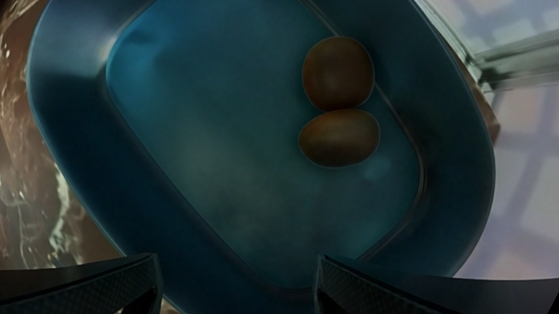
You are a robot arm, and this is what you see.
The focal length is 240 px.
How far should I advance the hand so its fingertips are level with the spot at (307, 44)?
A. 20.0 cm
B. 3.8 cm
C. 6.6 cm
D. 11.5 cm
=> C
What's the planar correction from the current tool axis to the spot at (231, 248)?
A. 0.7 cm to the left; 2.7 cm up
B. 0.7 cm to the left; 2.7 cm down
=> B
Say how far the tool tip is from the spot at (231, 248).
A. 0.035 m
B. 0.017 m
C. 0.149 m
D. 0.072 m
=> D
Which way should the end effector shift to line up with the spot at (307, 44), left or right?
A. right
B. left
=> A
